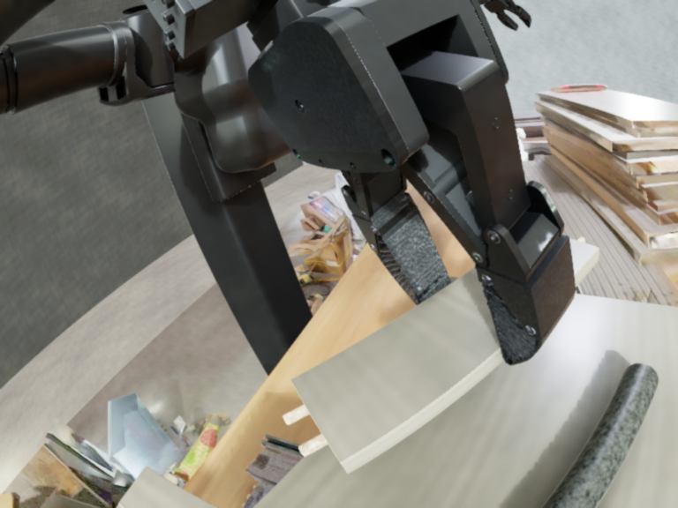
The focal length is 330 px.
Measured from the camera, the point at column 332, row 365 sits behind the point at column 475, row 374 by 0.031 m.
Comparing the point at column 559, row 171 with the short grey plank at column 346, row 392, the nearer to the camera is the short grey plank at column 346, row 392.
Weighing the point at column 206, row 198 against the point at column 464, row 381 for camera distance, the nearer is the point at column 464, row 381.
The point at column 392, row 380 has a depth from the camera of 0.148 m.
